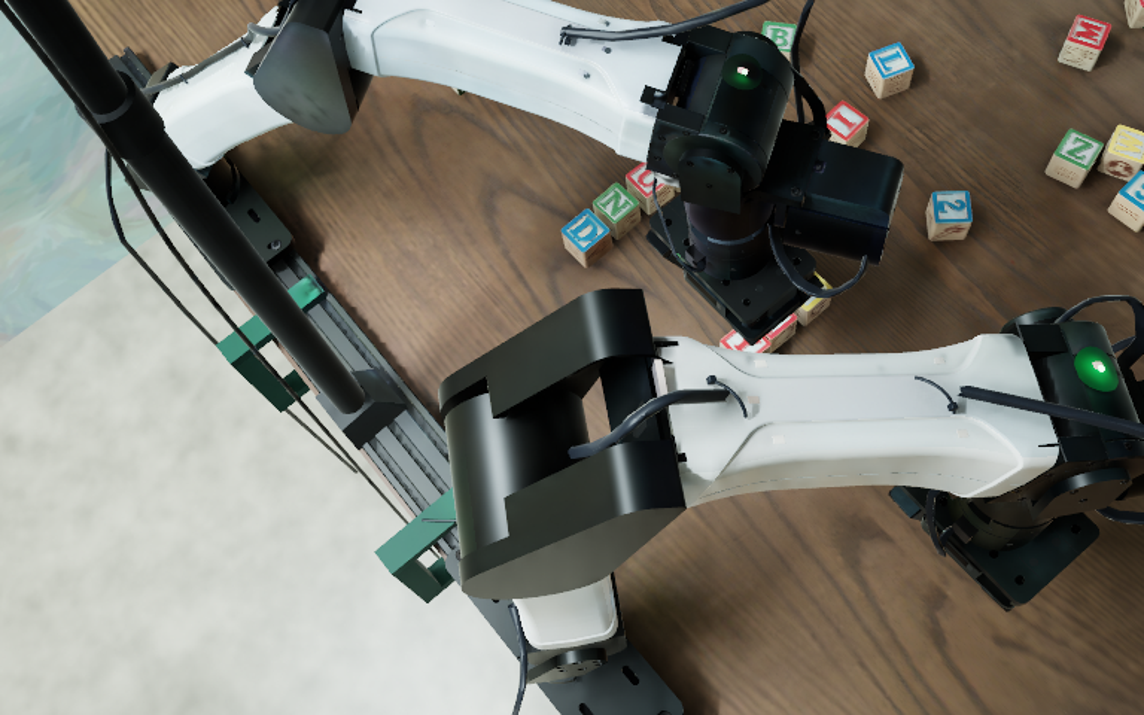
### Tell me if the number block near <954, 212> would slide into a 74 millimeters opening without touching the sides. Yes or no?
yes

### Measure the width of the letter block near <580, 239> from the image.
The real-world width of the letter block near <580, 239> is close to 40 millimeters.

